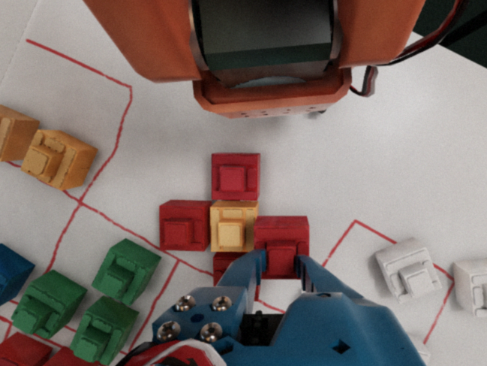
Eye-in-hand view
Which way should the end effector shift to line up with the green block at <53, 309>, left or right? Left.
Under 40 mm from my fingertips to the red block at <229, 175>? No.
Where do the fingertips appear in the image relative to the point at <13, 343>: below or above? Above.
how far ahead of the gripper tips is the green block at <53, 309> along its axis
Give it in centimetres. 4.0 cm.
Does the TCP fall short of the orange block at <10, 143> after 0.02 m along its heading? Yes.
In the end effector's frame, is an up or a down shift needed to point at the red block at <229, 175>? Up.
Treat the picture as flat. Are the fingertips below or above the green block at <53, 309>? Above.
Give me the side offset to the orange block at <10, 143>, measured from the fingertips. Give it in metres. Left by 0.184 m.
